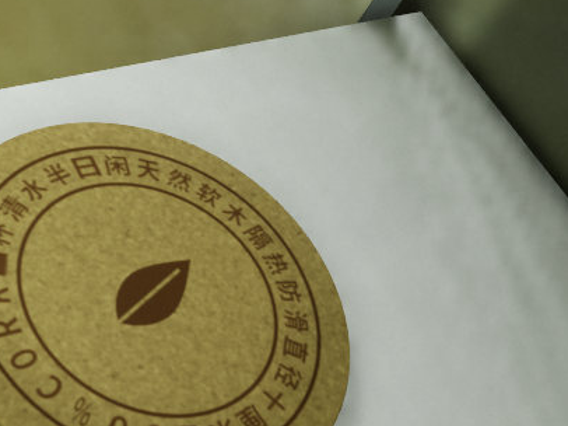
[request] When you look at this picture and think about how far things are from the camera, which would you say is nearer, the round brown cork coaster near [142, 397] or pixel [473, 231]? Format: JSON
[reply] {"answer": "round brown cork coaster near [142, 397]"}
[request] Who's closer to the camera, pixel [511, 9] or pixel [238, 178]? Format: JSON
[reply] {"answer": "pixel [238, 178]"}
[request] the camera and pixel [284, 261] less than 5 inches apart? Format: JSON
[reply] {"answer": false}
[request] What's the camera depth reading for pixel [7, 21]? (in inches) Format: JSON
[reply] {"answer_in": 21.6}
